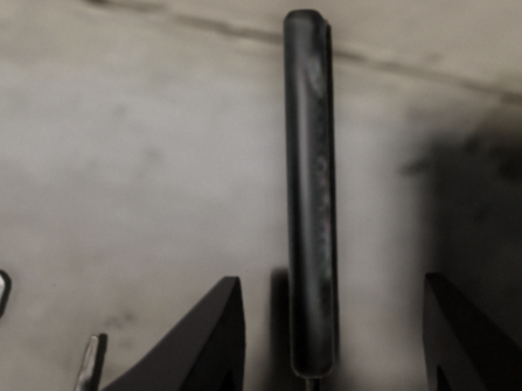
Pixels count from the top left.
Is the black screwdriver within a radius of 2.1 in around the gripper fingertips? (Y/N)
Y
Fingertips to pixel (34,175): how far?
Pixel (34,175) is located 2.9 in from the end effector's fingertips.
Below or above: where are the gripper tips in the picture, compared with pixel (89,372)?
In the picture, the gripper tips are above pixel (89,372).
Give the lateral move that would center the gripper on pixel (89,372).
Seen from the wrist camera, pixel (89,372) is offset from the fingertips by 2.0 in left.
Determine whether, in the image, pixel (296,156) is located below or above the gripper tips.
In the image, pixel (296,156) is above the gripper tips.
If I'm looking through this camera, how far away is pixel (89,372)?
The z-distance from the camera to pixel (89,372) is 5.4 in.
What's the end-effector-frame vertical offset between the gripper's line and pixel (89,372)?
In the end effector's frame, pixel (89,372)'s up/down displacement from the approach line is 1.2 in down.
